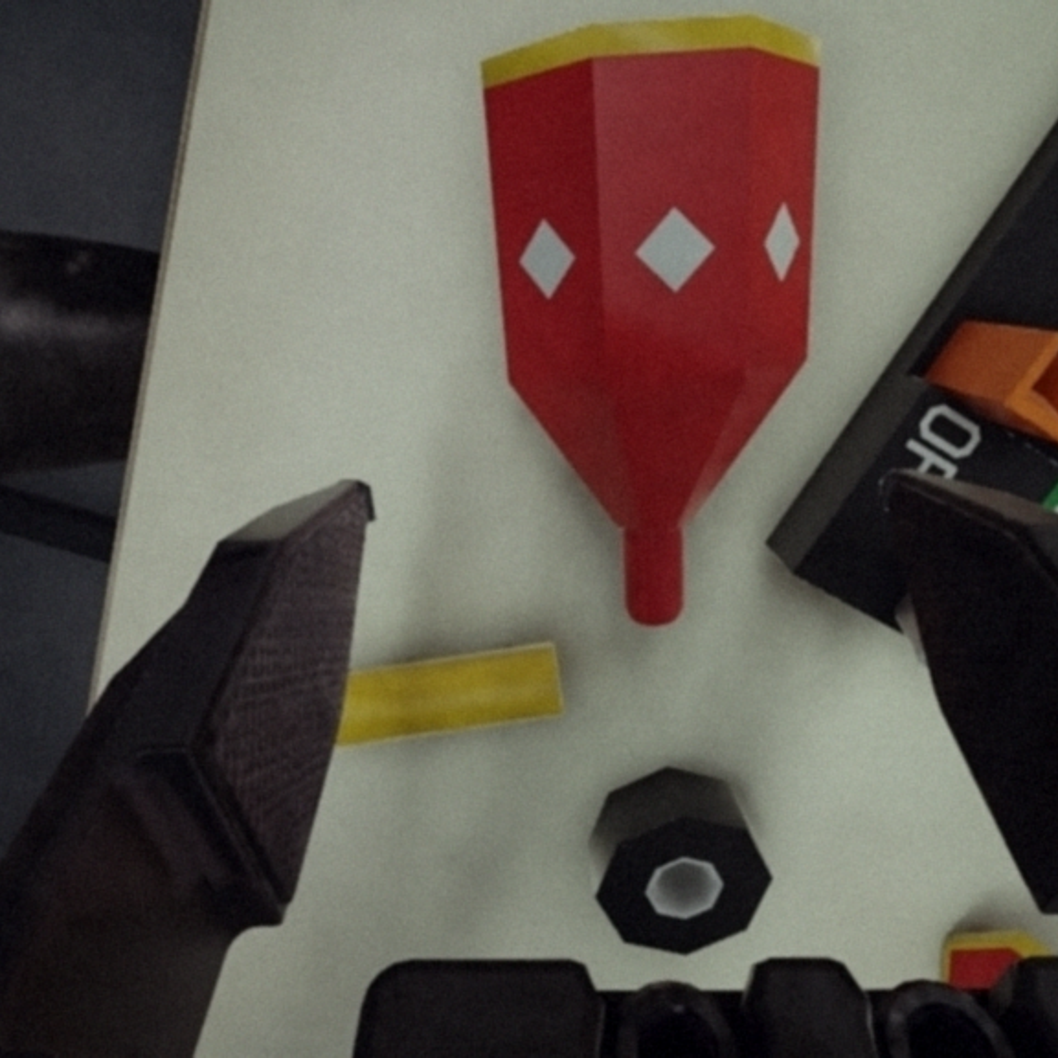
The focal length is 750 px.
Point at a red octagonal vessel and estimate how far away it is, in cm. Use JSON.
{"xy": [623, 340], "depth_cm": 11.8}
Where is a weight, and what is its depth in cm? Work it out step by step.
Location: (669, 893)
Endpoints: (636, 780), (709, 945)
Apparent size = √((709 - 636)² + (945 - 780)²) = 180 px
Physical size ≈ 4.8 cm
Distance from the camera = focal length × physical size / apparent size = 750 × 4.8 / 180 = 20.0 cm
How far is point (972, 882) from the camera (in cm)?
23.0
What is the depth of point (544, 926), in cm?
22.7
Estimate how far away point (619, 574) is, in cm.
19.0
